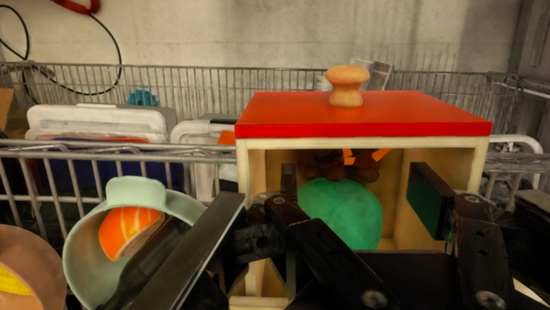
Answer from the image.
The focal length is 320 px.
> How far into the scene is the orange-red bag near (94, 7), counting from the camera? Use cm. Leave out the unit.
88.3
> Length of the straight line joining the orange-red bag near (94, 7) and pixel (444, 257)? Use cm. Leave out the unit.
104.9
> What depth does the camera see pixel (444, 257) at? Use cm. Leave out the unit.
9.6
